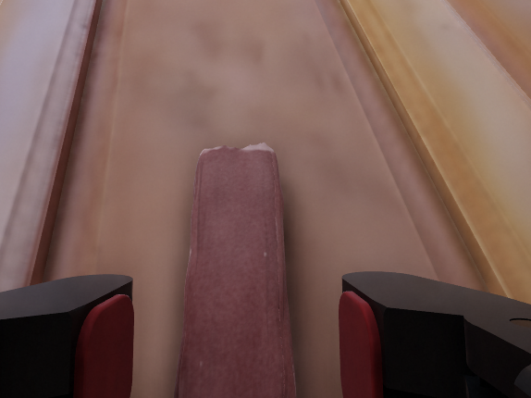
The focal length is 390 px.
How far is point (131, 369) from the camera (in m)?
0.113
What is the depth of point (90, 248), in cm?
17.5
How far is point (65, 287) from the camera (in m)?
0.112
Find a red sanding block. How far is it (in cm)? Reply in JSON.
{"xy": [227, 363], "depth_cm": 12.3}
